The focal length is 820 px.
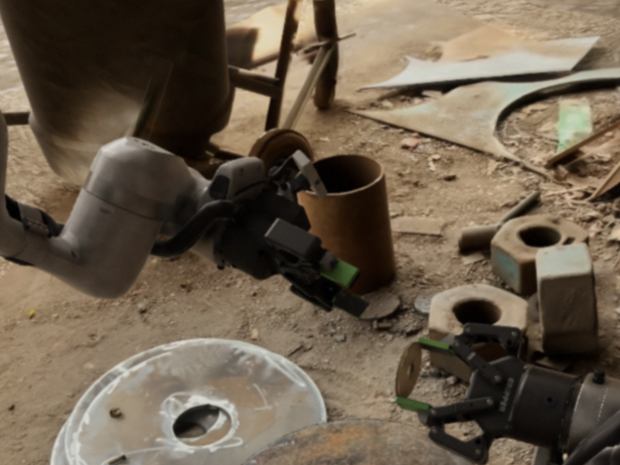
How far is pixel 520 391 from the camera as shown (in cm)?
76.0

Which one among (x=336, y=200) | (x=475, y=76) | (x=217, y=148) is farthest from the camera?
(x=475, y=76)

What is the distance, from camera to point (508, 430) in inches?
30.37

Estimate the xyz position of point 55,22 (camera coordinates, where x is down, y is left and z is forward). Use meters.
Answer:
(-0.378, 0.459, 1.523)

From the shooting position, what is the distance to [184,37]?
158.8 centimetres

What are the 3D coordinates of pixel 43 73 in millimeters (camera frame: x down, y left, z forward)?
(-302, 509, 1610)

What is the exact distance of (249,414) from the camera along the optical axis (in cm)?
124.8

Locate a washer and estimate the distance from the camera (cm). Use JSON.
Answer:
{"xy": [402, 376], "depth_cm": 82.6}

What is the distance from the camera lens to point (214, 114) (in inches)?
68.55

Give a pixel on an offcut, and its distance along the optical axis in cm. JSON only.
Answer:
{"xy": [546, 56], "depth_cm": 243.8}

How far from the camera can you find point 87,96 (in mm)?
1603

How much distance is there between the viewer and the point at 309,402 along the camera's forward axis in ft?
4.143

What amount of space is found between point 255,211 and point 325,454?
1.235 ft

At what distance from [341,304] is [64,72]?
899 millimetres

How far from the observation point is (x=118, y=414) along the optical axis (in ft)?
4.109

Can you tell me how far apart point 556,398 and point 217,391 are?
674 millimetres

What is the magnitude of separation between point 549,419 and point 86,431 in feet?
2.474

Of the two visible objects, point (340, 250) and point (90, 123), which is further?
point (90, 123)

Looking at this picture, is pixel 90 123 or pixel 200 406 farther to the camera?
pixel 90 123
